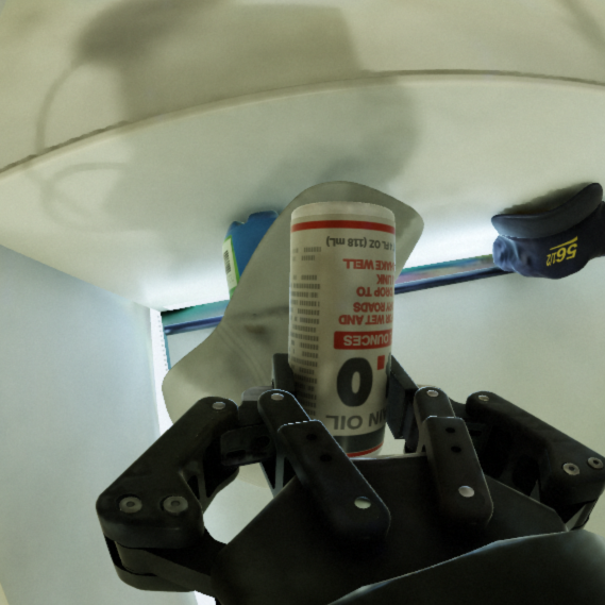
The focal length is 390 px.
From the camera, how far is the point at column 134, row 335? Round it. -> about 51 cm
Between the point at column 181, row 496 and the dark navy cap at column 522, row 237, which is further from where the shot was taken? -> the dark navy cap at column 522, row 237
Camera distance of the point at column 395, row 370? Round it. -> about 15 cm
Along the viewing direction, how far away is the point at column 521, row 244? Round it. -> about 47 cm
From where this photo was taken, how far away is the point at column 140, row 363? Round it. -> about 51 cm
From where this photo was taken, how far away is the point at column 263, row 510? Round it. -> about 8 cm
